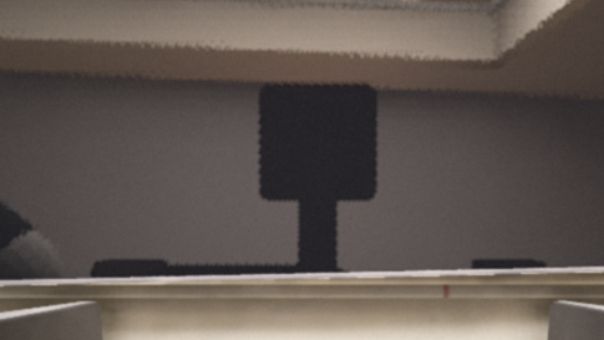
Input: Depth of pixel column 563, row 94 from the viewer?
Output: 10.0 cm
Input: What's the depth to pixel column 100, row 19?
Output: 10.2 cm
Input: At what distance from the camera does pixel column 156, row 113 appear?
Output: 10.1 cm
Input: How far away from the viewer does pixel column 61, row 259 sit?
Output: 9.8 cm
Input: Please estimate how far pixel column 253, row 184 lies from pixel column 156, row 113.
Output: 2.1 cm
